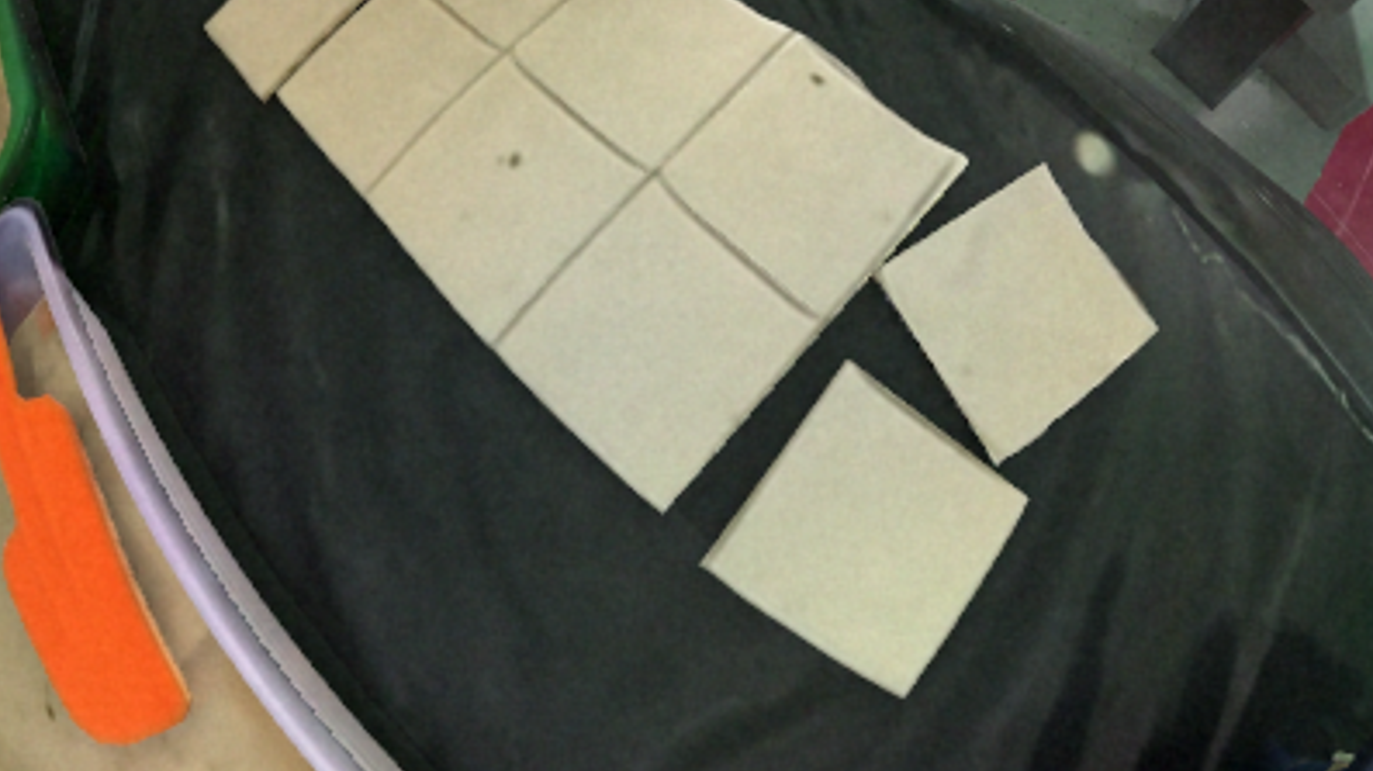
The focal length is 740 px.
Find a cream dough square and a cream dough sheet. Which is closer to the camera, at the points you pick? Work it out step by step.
Cream dough square: at (371, 74), depth ≈ 17.2 cm
Cream dough sheet: at (876, 530), depth ≈ 14.8 cm
Comparison: 14.8 < 17.2
Closer: cream dough sheet
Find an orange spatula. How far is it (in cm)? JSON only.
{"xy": [119, 703], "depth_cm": 12.1}
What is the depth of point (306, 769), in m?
0.12
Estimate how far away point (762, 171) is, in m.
0.16
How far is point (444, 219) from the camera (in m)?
0.16
